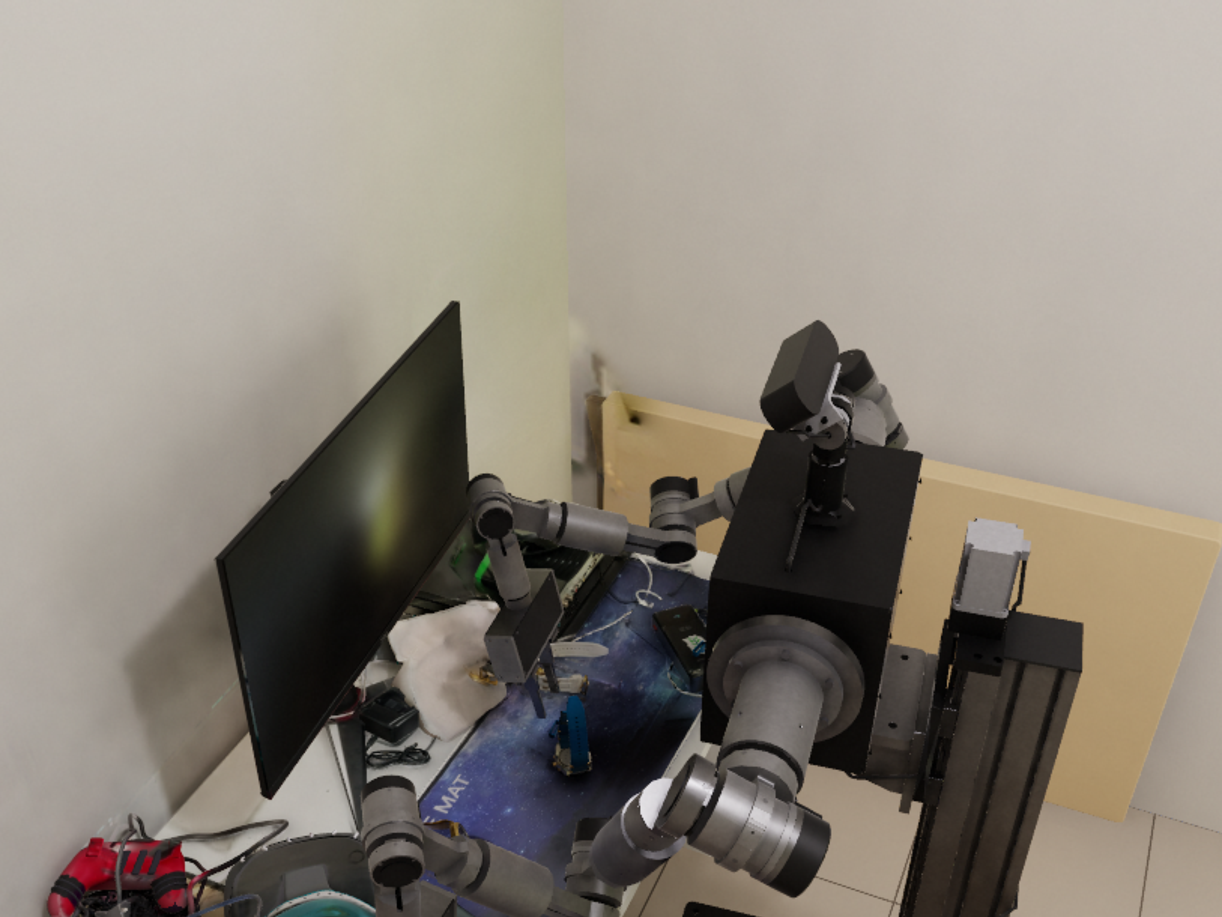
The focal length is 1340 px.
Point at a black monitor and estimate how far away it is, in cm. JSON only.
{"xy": [397, 522], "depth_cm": 184.1}
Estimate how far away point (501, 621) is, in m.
1.814
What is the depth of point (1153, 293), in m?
2.216
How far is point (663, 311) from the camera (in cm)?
262.0
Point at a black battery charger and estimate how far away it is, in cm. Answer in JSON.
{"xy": [399, 723], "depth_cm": 194.7}
